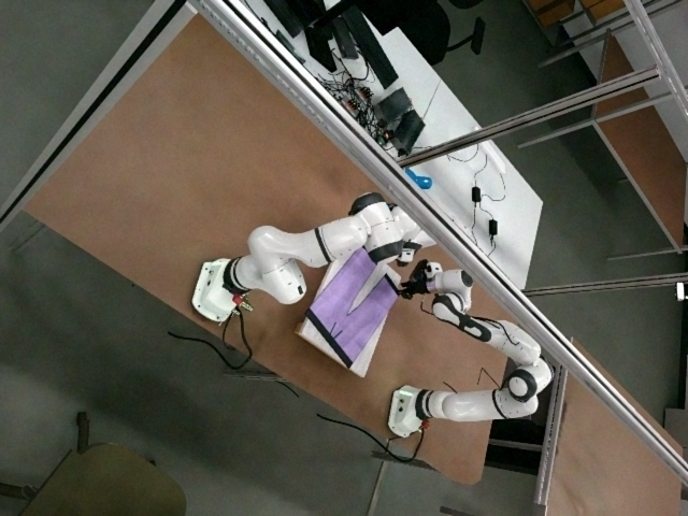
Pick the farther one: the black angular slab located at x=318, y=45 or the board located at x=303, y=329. black angular slab
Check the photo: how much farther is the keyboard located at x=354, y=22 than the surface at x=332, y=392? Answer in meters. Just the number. 0.37
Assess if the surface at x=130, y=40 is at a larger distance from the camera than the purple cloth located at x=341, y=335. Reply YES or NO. NO
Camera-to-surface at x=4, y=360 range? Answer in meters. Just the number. 2.01
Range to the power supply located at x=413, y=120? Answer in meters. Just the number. 2.63
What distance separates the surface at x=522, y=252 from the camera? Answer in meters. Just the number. 3.24
